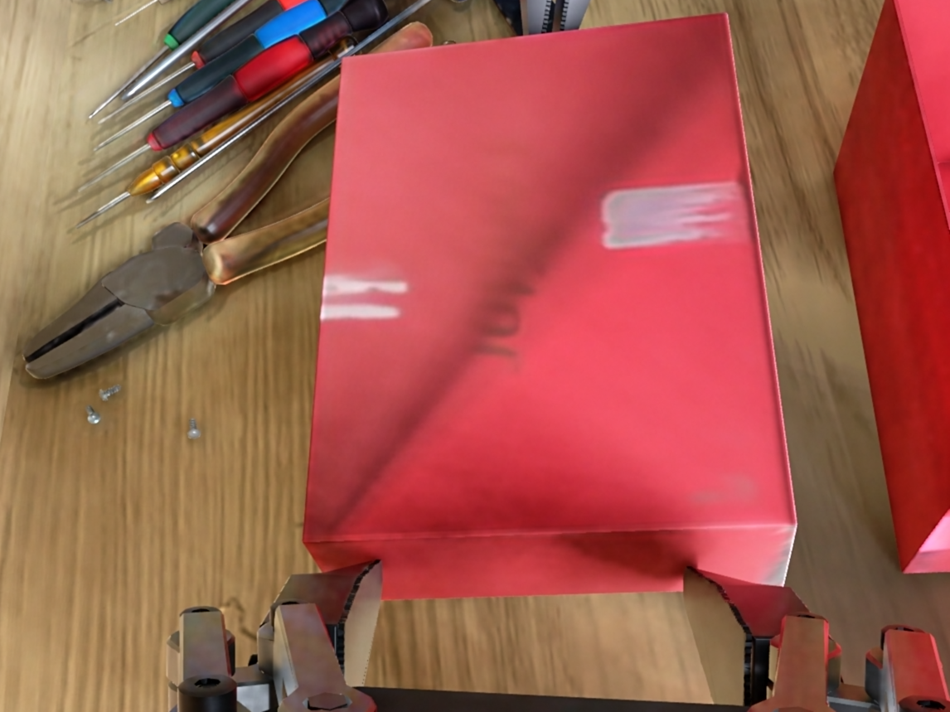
(1) please estimate depth for the pliers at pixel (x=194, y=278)
Solution: Maybe 38.7 centimeters.
(2) In which direction and by how much should the end effector translate sideways to align with the pliers?
Solution: My estimate is 10.7 centimeters to the left.
(3) For the pliers, give the up-or-down offset from the gripper's boresight in the wrist image.
Solution: It's 5.5 centimeters up.
